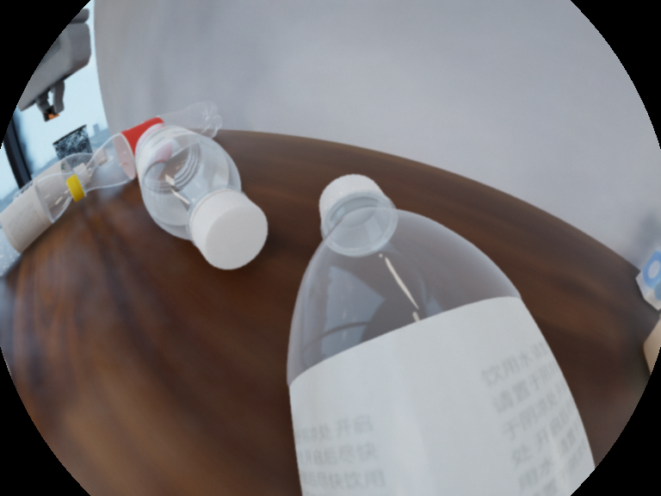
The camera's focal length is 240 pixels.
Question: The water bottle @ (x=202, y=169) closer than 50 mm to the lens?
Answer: No

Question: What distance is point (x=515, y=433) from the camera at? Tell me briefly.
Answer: Close to 16 mm.

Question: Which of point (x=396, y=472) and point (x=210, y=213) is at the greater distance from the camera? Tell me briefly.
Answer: Point (x=210, y=213) is the more distant one.

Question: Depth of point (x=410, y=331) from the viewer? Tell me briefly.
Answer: Point (x=410, y=331) sits about 31 mm away.

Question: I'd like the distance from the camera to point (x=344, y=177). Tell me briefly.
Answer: That's 100 mm.

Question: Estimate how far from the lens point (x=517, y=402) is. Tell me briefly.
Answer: Roughly 19 mm.

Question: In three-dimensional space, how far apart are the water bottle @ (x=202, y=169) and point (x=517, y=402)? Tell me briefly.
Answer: Roughly 129 mm.

